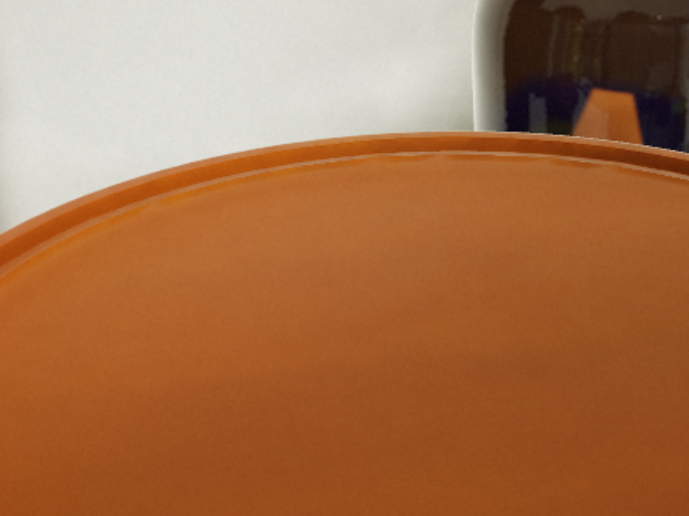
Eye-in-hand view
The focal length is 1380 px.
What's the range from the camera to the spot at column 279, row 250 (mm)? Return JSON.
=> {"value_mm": 99}
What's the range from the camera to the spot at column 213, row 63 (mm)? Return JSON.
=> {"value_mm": 325}
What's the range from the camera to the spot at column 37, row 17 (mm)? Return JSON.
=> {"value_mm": 315}
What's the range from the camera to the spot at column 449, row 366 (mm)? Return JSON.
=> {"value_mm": 84}
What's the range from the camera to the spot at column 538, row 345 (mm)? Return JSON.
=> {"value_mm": 86}
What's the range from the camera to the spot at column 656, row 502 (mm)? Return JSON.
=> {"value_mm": 71}
